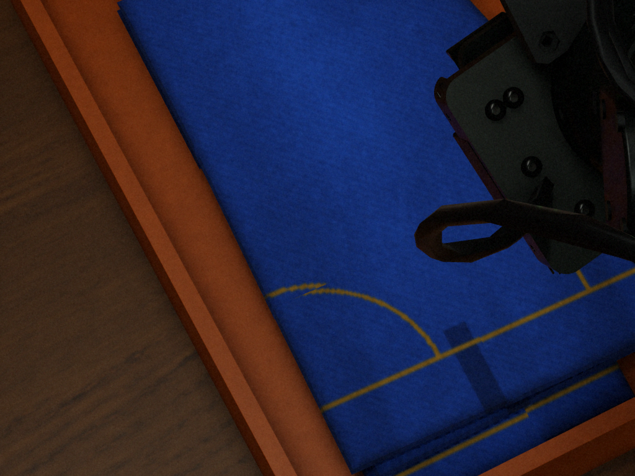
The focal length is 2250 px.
camera-to-point at column 203, row 185 minus camera-to-point at column 559, row 26? Use a full sentence. The depth of the point at column 203, row 185 exceeds that of the point at column 559, row 26 by 403 mm.
Find the distance between the point at column 213, row 8 and the camera. Use a full sentence. Along the camera's viewing axis, the point at column 213, row 8 is 1028 mm out.
Depth to the point at column 250, row 205, please. Use a full sentence. In camera coordinates, the point at column 250, row 205 has a depth of 982 mm.
Which one is deeper in the image, the point at column 574, row 24 or the point at column 306, row 340? Use a full sentence. When the point at column 306, row 340 and the point at column 574, row 24 are compared by camera distance, the farther is the point at column 306, row 340.
Taking depth into account, what's the distance between the point at column 250, row 205 and the point at column 574, row 24? Use a full sentence. The point at column 250, row 205 and the point at column 574, row 24 are 392 mm apart.
What's the depth to the point at column 375, row 8? Use a full sentence. The distance between the lens and the point at column 375, row 8 is 1023 mm.
distance the point at column 559, row 26 and the point at column 306, row 340
Use a full sentence. The estimated distance from the point at column 306, row 340 to the point at column 559, row 26 is 370 mm.
